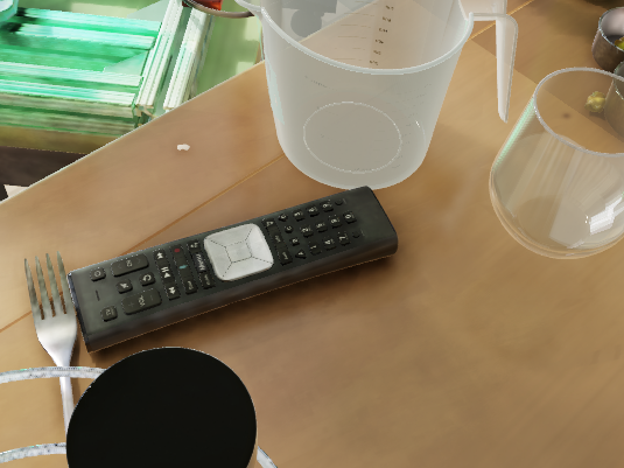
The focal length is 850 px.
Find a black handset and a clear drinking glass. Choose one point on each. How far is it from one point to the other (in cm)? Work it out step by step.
Black handset: at (194, 277), depth: about 48.0 cm
Clear drinking glass: at (596, 191), depth: about 46.9 cm
Gap across the image: about 23.0 cm
Depth gap = 48.0 - 46.9 = 1.1 cm
Straight-line distance = sqrt(gap across the image^2 + depth gap^2) = sqrt(23.0^2 + 1.1^2) = 23.0 cm
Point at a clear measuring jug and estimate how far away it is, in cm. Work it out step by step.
Pixel: (380, 100)
Edge pixels: (268, 86), (505, 10)
Size in the image = sqrt((505 - 268)^2 + (86 - 10)^2) = 249 px
True size: about 15.1 cm
Depth = focal length * true size / size in the image = 850 * 15.1 / 249 = 51.5 cm
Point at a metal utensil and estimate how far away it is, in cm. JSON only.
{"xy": [50, 335], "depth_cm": 47.5}
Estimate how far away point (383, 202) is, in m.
0.561
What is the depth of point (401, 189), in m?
0.569
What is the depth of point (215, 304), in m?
0.479
